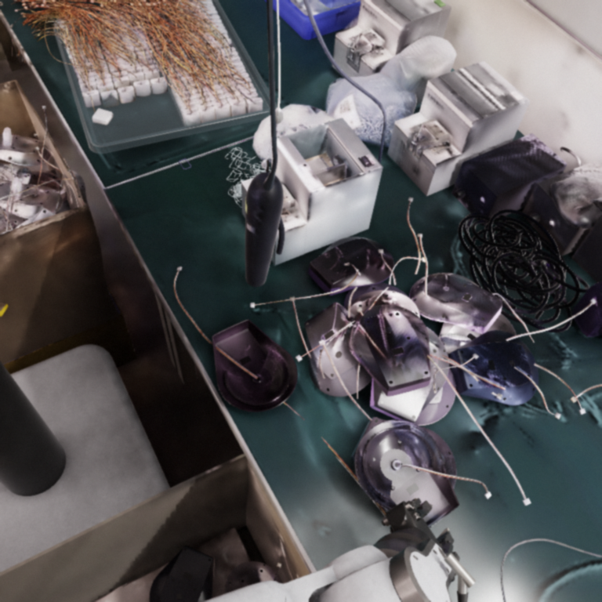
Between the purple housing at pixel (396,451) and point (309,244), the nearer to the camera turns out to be the purple housing at pixel (396,451).
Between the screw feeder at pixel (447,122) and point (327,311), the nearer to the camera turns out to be point (327,311).
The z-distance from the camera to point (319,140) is 100.6 cm.
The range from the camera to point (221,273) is 98.7 cm.
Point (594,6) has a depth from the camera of 98.3 cm.
